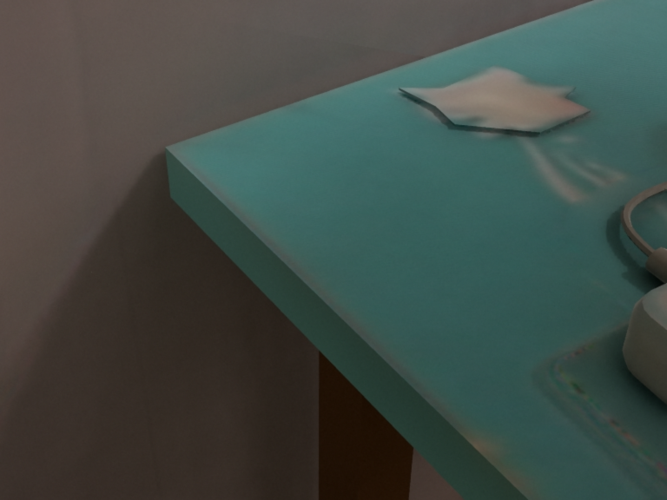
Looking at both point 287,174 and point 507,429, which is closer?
point 507,429

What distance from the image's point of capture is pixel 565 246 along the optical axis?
0.359 m

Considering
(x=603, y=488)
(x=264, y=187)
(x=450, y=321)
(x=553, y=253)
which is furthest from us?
(x=264, y=187)

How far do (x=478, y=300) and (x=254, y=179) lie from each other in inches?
4.18

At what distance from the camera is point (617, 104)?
1.437ft

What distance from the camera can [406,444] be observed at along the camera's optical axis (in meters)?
0.509

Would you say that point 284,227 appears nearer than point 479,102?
Yes

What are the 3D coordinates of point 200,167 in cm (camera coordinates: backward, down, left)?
(-39.6, -3.2, 5.3)

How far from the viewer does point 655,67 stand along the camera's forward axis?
0.465 meters

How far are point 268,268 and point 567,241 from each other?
10.8 cm

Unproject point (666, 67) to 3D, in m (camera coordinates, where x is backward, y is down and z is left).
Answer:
(-0.465, -0.085, -0.154)

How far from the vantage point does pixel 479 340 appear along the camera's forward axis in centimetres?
32.1

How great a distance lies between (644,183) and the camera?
1.283 feet

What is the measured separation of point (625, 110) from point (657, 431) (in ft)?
0.605

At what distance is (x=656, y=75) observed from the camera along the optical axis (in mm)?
459

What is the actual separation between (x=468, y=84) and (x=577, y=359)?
17.0 cm

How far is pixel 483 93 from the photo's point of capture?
0.440m
